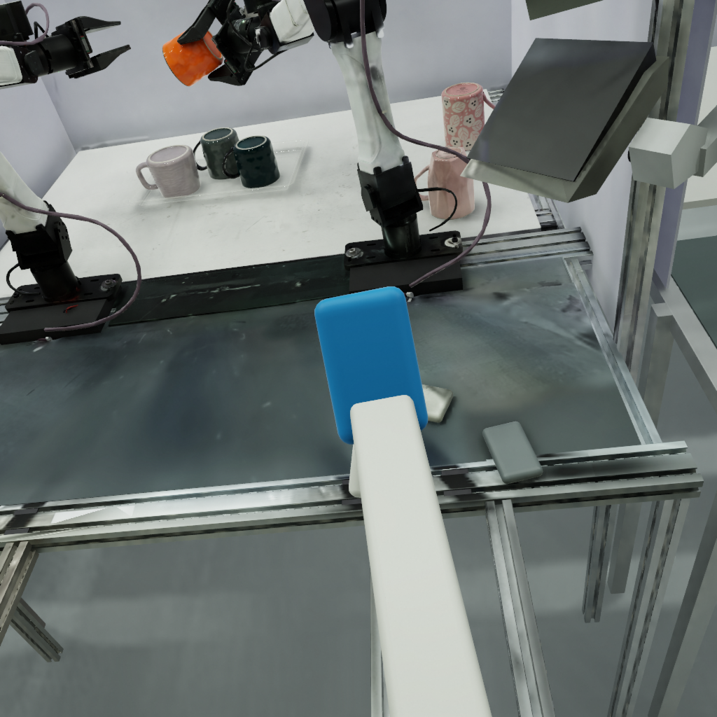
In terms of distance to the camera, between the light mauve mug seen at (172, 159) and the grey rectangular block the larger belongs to the light mauve mug.
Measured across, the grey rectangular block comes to 0.05 m.
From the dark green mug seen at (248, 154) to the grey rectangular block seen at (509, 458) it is 0.93 m.
